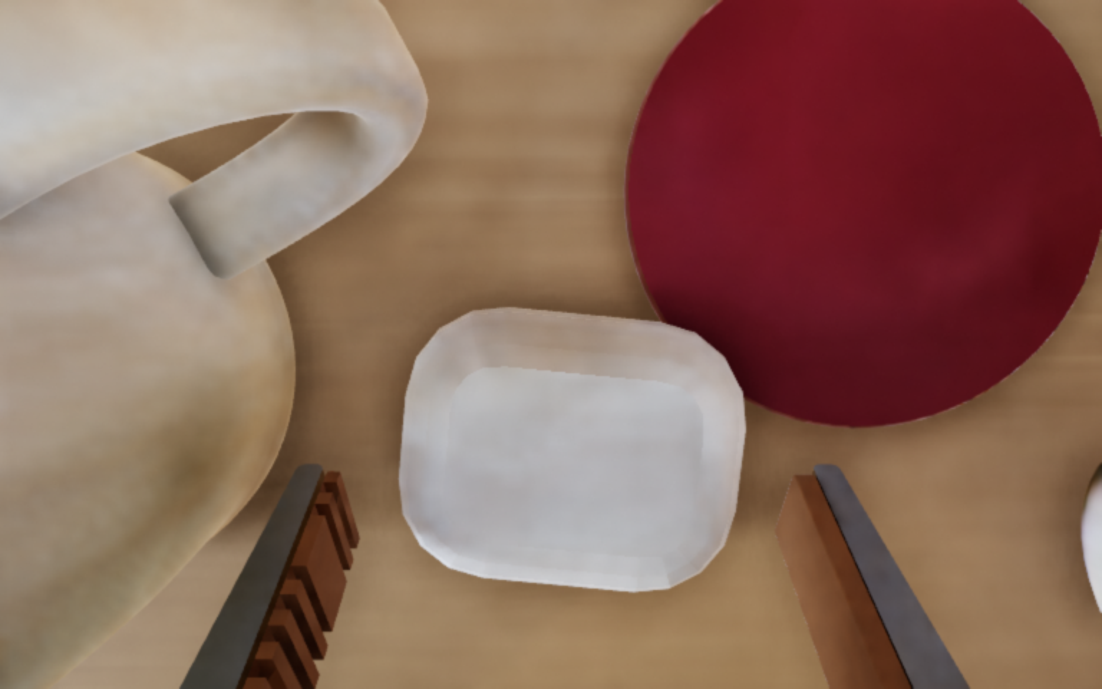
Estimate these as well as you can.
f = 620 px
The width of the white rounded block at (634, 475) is 5.4 centimetres.
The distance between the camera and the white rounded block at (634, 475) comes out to 9.6 centimetres.
